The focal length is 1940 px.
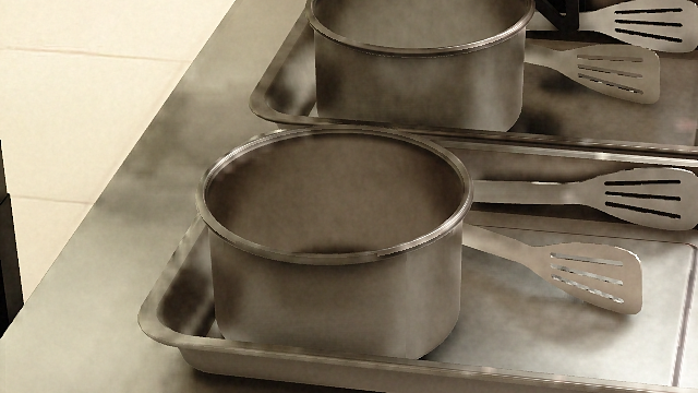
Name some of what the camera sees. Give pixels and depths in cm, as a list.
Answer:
- steel pot (388, 239): 133.8 cm

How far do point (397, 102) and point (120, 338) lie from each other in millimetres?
304

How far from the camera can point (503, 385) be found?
1168 millimetres

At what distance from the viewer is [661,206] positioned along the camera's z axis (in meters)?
1.36

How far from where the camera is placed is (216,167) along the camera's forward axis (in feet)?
4.14

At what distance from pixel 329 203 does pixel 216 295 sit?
12.8 centimetres

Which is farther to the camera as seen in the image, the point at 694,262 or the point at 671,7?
the point at 671,7

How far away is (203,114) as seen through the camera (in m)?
1.55

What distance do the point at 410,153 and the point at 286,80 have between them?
9.98 inches

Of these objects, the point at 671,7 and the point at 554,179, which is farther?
the point at 671,7

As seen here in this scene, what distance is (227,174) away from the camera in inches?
50.20

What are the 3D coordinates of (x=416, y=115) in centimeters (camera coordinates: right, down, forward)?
(5.0, -6.1, 144.7)

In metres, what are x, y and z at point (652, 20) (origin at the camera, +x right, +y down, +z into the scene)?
(0.252, -0.146, 1.610)

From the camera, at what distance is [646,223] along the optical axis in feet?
4.48

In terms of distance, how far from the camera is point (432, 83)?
1434mm

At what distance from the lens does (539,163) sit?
138.7cm

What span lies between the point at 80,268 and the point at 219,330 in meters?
0.13

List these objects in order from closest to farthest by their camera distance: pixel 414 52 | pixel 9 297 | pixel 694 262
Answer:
pixel 694 262 < pixel 414 52 < pixel 9 297
